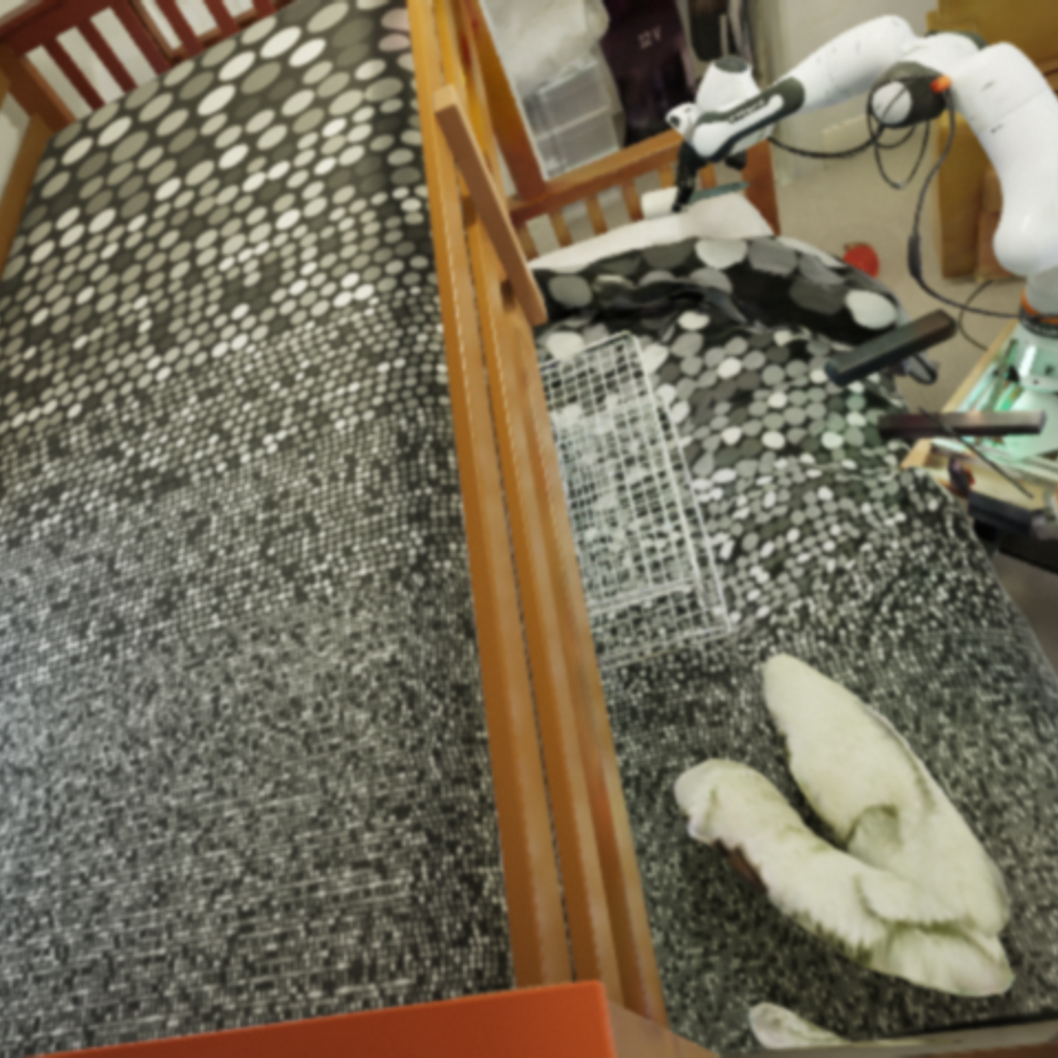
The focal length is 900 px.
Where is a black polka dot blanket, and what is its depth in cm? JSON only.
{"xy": [752, 289], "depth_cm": 203.6}
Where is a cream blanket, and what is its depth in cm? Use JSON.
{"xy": [907, 867], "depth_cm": 129.4}
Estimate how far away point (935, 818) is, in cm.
133.0
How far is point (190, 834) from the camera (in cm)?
86.8
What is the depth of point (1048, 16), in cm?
243.9
